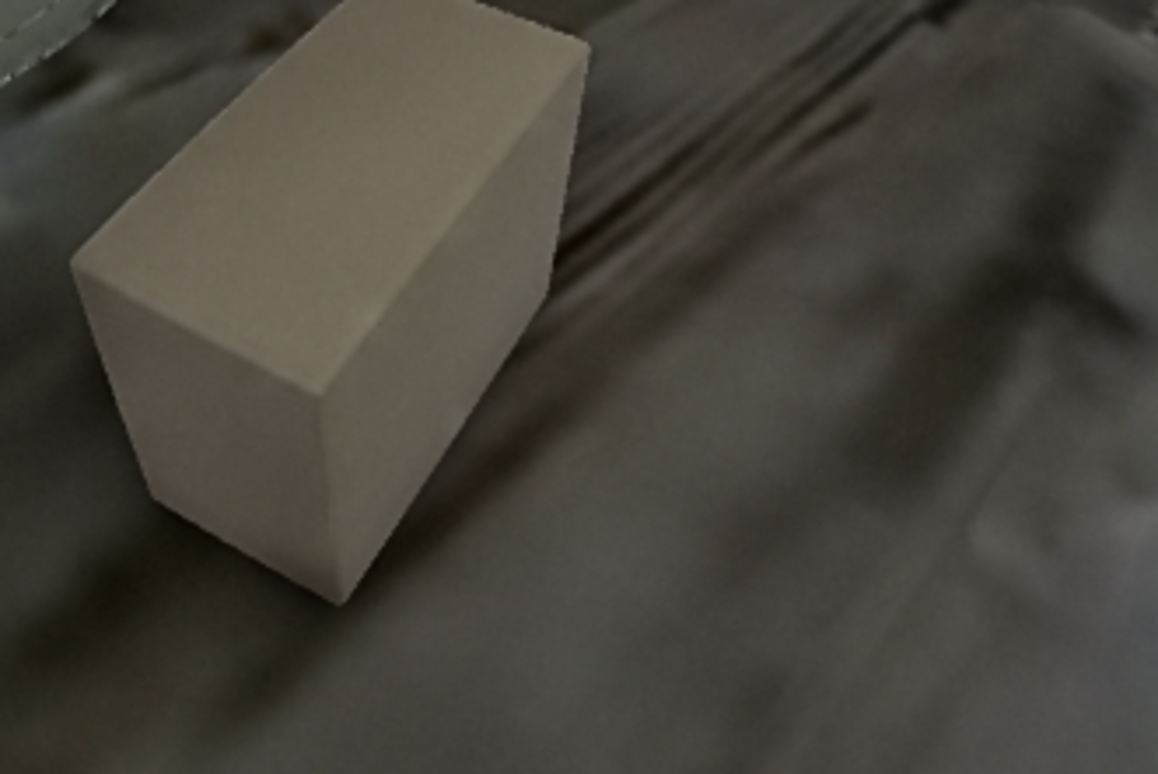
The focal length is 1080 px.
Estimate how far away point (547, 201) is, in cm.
26.2
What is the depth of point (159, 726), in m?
0.218
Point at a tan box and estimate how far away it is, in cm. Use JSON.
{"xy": [337, 387], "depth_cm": 17.9}
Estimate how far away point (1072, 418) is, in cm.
29.1
